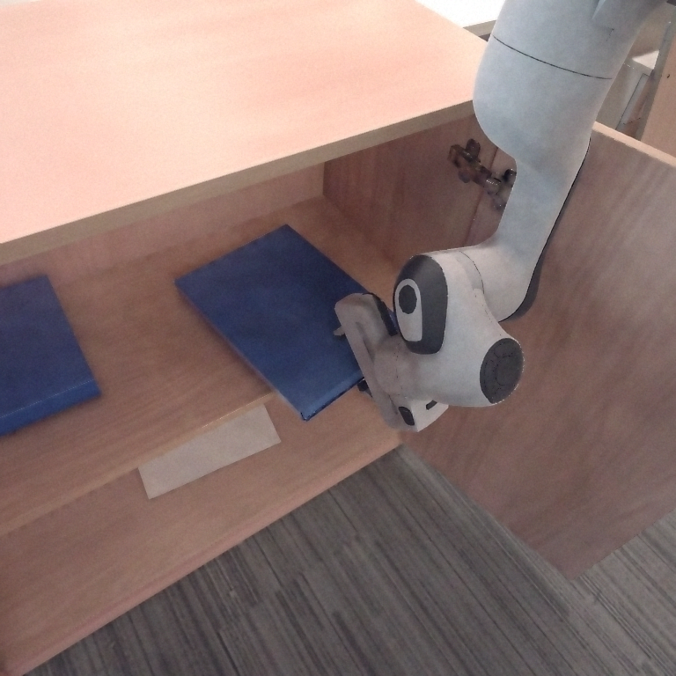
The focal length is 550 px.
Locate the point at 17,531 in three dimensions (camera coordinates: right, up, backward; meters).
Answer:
(-0.614, -0.370, -1.047)

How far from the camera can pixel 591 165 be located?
24.11 inches

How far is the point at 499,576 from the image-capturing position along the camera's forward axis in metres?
1.13

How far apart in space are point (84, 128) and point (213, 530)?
0.82 metres

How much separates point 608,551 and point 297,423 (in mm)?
656

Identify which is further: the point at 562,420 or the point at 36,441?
the point at 562,420

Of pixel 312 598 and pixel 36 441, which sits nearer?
pixel 36 441

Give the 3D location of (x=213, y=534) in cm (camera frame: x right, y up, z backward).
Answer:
(-24.4, -38.5, -107.1)

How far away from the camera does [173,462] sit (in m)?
1.16

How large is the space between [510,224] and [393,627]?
0.82 m

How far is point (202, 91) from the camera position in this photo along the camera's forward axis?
1.764 feet

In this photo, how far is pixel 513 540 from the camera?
118.3 centimetres

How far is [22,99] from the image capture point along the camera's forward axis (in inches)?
19.89

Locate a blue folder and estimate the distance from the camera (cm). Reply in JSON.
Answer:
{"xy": [264, 324], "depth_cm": 83.8}

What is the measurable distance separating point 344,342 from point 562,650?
763 millimetres

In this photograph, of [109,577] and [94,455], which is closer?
[94,455]

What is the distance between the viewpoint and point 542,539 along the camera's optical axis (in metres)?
1.08

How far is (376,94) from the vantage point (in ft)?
1.84
